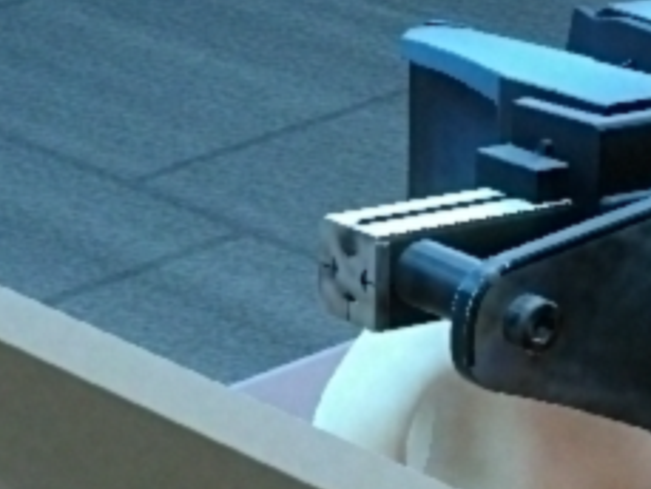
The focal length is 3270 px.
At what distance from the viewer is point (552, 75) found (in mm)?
341

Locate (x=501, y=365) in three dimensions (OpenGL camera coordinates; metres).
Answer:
(0.017, -0.011, -0.307)

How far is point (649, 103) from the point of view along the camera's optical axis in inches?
13.07

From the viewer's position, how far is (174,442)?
7.91 inches

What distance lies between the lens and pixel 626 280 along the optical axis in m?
0.31

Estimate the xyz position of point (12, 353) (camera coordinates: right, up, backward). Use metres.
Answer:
(-0.020, -0.007, -0.212)

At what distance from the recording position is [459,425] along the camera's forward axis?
0.37m

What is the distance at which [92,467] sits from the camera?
21.0 centimetres

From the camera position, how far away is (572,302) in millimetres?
310

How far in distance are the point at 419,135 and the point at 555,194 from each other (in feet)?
0.14

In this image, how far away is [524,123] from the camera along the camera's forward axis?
0.34m

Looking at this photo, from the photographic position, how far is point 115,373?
0.21 m

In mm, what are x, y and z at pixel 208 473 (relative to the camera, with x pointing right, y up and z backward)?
(-7, -14, -199)
